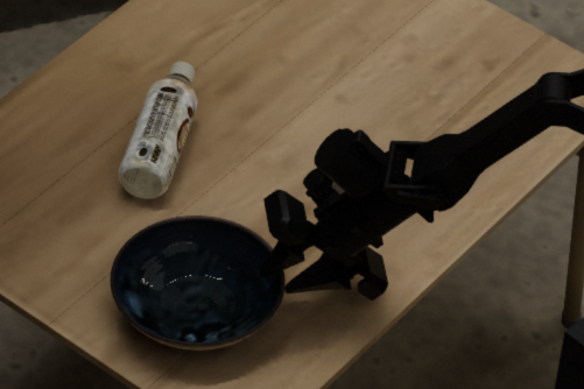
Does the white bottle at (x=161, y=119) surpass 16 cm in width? no
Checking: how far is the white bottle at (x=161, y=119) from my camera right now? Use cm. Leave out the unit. 330
